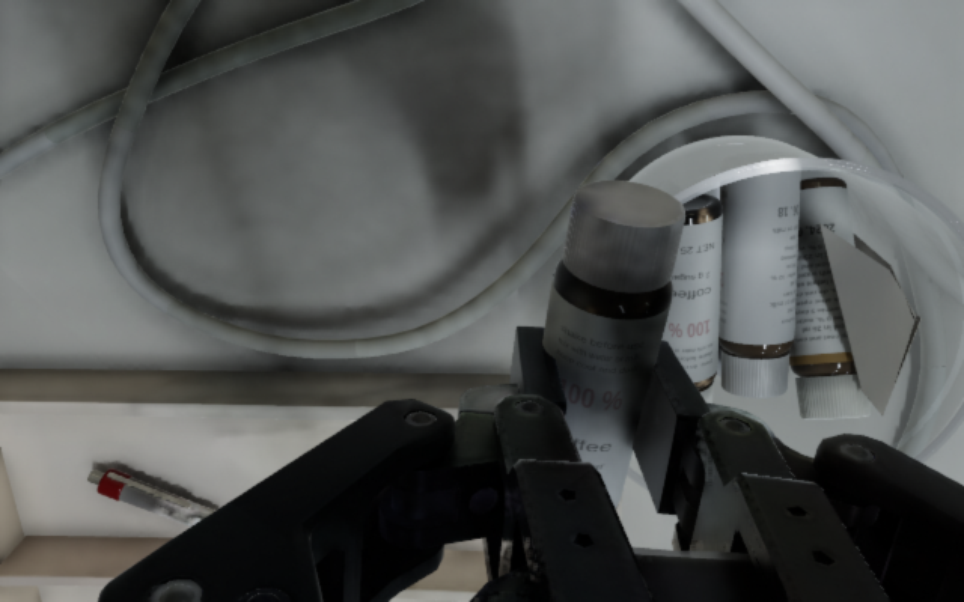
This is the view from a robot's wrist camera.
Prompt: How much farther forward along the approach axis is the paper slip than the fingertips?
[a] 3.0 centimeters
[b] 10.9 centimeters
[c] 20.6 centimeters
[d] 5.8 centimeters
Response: d

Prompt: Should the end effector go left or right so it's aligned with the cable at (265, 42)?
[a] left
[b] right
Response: a

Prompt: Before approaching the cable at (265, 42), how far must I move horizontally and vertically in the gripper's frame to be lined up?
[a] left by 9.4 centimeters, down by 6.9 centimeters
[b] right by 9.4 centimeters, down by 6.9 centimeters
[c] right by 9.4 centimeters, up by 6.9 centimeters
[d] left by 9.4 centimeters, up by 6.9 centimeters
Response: d

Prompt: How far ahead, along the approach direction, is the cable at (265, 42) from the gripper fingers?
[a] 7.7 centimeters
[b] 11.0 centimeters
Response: b

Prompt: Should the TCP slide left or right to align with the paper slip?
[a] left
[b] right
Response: b

